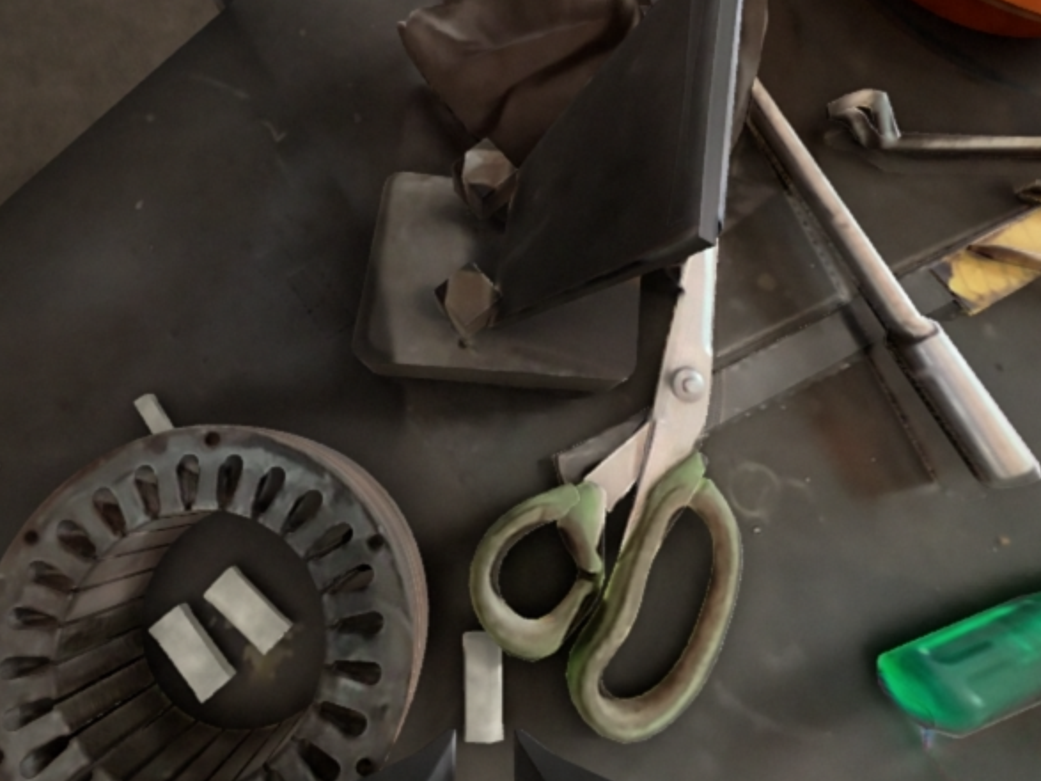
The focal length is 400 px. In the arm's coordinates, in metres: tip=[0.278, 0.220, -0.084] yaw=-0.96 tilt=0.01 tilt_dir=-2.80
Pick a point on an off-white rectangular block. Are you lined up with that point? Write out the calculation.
Off-white rectangular block: pixel (485, 657)
Spot straight below the gripper: (484, 739)
Offset right in the image ≈ 0.001 m
Offset up in the image ≈ 0.025 m
Image right, in the arm's axes = (cos(yaw), sin(yaw)) = (cos(-0.96), sin(-0.96)) = (0.574, -0.819)
Image up, in the arm's axes = (-sin(yaw), cos(yaw)) = (0.819, 0.574)
Move = offset right * image right + offset up * image up = 0.001 * (0.574, -0.819) + 0.025 * (0.819, 0.574) = (0.021, 0.014) m
Target = tip + move = (0.278, 0.220) + (0.021, 0.014) = (0.299, 0.234) m
Length of the move = sqrt(0.021^2 + 0.014^2) = 0.025 m
Lined up (within 0.02 m)? 0.025 >= 0.02, so no
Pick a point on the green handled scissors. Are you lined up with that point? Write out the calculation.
Green handled scissors: pixel (680, 398)
Spot straight below the gripper: (484, 739)
Offset right in the image ≈ 0.073 m
Offset up in the image ≈ 0.115 m
Image right, in the arm's axes = (cos(yaw), sin(yaw)) = (cos(-0.96), sin(-0.96)) = (0.574, -0.819)
Image up, in the arm's axes = (-sin(yaw), cos(yaw)) = (0.819, 0.574)
Move = offset right * image right + offset up * image up = 0.073 * (0.574, -0.819) + 0.115 * (0.819, 0.574) = (0.136, 0.006) m
Target = tip + move = (0.278, 0.220) + (0.136, 0.006) = (0.414, 0.226) m
Length of the move = sqrt(0.136^2 + 0.006^2) = 0.136 m
Lined up (within 0.02 m)? 0.136 >= 0.02, so no
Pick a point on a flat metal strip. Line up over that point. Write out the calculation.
Flat metal strip: pixel (843, 331)
Spot straight below the gripper: (484, 739)
Offset right in the image ≈ 0.141 m
Offset up in the image ≈ 0.142 m
Image right, in the arm's axes = (cos(yaw), sin(yaw)) = (cos(-0.96), sin(-0.96)) = (0.574, -0.819)
Image up, in the arm's axes = (-sin(yaw), cos(yaw)) = (0.819, 0.574)
Move = offset right * image right + offset up * image up = 0.141 * (0.574, -0.819) + 0.142 * (0.819, 0.574) = (0.197, -0.034) m
Target = tip + move = (0.278, 0.220) + (0.197, -0.034) = (0.475, 0.186) m
Length of the move = sqrt(0.197^2 + (-0.034)^2) = 0.200 m
Lined up to begin with (within 0.02 m)? 0.200 >= 0.02, so no
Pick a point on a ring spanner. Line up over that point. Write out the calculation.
Ring spanner: pixel (995, 146)
Spot straight below the gripper: (484, 739)
Offset right in the image ≈ 0.212 m
Offset up in the image ≈ 0.221 m
Image right, in the arm's axes = (cos(yaw), sin(yaw)) = (cos(-0.96), sin(-0.96)) = (0.574, -0.819)
Image up, in the arm's axes = (-sin(yaw), cos(yaw)) = (0.819, 0.574)
Move = offset right * image right + offset up * image up = 0.212 * (0.574, -0.819) + 0.221 * (0.819, 0.574) = (0.303, -0.047) m
Target = tip + move = (0.278, 0.220) + (0.303, -0.047) = (0.581, 0.173) m
Length of the move = sqrt(0.303^2 + (-0.047)^2) = 0.307 m
Lined up to begin with (within 0.02 m)? 0.307 >= 0.02, so no
